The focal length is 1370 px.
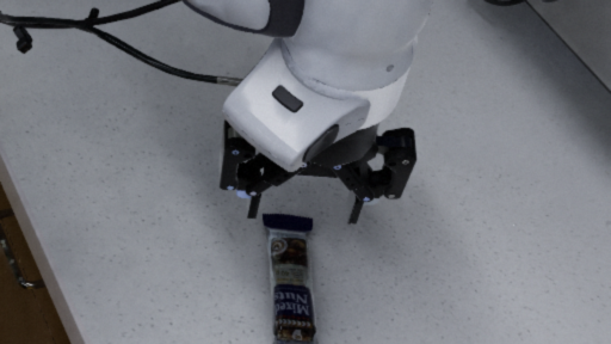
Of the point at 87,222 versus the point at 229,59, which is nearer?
the point at 87,222

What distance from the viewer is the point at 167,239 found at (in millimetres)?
1200

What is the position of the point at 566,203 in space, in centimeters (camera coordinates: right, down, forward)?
(24.8, 3.0, 130.6)

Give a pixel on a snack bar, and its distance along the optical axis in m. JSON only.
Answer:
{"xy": [295, 299], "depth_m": 1.141}

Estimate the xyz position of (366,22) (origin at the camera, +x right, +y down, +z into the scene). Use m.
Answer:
(0.037, -0.089, 0.818)

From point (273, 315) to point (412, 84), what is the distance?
373 mm

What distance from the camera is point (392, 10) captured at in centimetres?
81.1

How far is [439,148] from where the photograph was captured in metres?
1.341

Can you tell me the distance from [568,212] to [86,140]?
0.458 meters

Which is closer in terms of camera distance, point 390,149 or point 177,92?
point 390,149

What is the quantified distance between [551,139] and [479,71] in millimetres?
119

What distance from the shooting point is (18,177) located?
4.041 feet

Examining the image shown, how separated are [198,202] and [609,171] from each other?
41.1 centimetres

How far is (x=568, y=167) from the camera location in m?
1.346

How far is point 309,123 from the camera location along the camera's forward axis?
0.877 m

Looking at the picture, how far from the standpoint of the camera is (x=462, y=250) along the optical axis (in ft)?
4.068

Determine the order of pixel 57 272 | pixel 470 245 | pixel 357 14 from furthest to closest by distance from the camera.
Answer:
pixel 470 245 → pixel 57 272 → pixel 357 14

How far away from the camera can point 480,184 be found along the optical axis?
4.298ft
